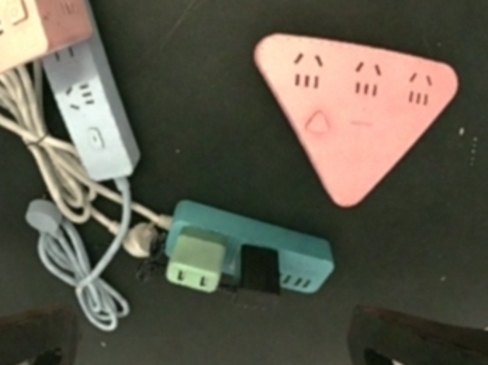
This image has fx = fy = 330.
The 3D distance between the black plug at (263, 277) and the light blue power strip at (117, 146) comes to 15.7 centimeters.
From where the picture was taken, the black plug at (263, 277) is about 26.0 centimeters away.
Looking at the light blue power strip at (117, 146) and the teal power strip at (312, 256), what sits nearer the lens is the light blue power strip.
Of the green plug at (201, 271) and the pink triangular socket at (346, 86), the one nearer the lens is the pink triangular socket.
